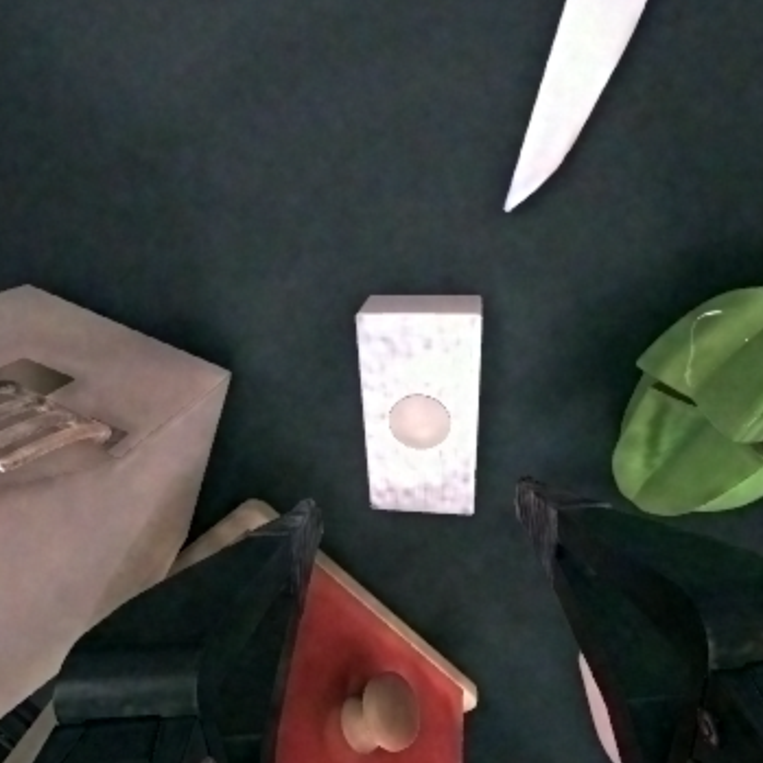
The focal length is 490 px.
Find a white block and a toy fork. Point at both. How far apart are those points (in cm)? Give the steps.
White block: pixel (440, 398), depth ≈ 14.8 cm
Toy fork: pixel (71, 418), depth ≈ 10.1 cm
Gap across the image ≈ 8.1 cm
Depth gap = 14.8 - 10.1 = 4.7 cm
Total distance = sqrt(gap across the image^2 + depth gap^2) = sqrt(8.1^2 + 4.7^2) = 9.4 cm
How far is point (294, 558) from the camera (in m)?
0.119
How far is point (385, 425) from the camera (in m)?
0.155
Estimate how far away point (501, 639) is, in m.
0.225
